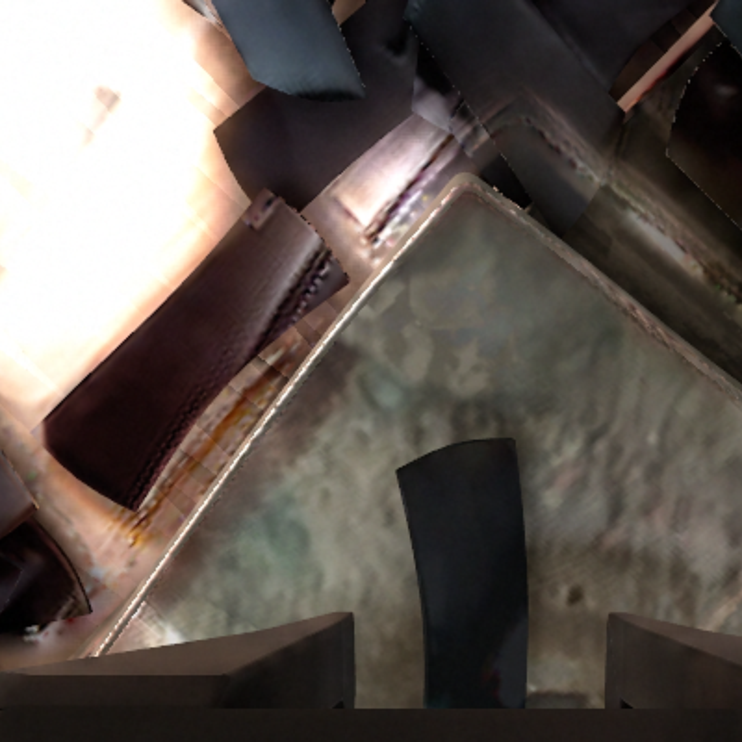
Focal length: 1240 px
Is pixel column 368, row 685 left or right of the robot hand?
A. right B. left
B
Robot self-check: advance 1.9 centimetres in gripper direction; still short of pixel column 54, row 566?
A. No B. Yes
B
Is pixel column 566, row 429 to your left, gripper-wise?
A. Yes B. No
B
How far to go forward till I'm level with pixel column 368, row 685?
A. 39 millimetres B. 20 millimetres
B
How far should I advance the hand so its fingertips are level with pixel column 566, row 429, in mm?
21 millimetres.
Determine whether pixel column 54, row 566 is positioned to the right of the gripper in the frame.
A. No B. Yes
A
